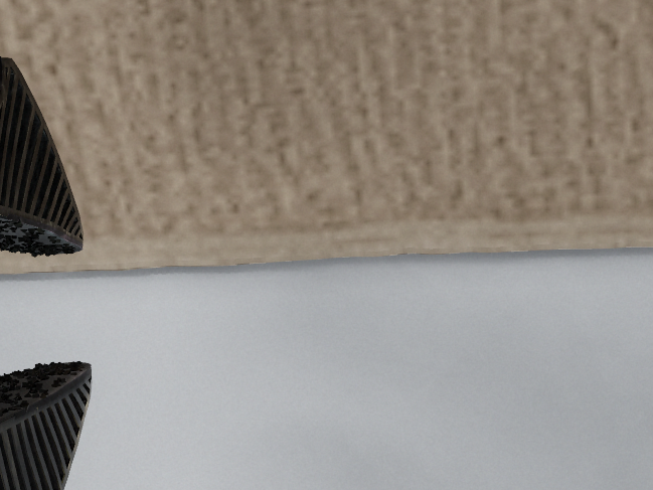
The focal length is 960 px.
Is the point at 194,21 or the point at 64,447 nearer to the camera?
the point at 64,447

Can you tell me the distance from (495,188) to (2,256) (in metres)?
0.131

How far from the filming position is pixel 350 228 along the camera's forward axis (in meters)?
0.244

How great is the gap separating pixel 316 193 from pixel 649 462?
11.1cm

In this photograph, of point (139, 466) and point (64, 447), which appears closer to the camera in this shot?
point (64, 447)

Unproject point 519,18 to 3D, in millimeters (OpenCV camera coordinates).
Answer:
(46, -54, 225)

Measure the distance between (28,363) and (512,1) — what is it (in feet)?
0.534

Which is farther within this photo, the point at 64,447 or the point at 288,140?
the point at 288,140

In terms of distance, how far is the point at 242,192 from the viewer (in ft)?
0.806

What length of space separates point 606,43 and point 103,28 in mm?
122

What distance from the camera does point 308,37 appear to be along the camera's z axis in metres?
0.232

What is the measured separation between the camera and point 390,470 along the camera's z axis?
25.8 centimetres

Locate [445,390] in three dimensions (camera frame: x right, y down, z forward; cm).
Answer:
(3.1, 3.9, 25.2)

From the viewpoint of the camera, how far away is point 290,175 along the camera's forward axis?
0.241m

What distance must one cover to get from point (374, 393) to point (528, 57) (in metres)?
0.096

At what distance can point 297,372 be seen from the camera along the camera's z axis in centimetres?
25.9

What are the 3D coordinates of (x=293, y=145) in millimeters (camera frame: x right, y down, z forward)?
(-8, -25, 239)

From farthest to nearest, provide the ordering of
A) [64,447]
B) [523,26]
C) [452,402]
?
[452,402] → [523,26] → [64,447]

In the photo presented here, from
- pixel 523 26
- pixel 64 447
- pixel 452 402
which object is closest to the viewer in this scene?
pixel 64 447

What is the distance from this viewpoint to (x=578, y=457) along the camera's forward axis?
0.248 metres

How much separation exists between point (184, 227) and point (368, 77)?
0.204 ft

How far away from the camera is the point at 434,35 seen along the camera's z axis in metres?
0.230

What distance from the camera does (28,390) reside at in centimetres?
17.8
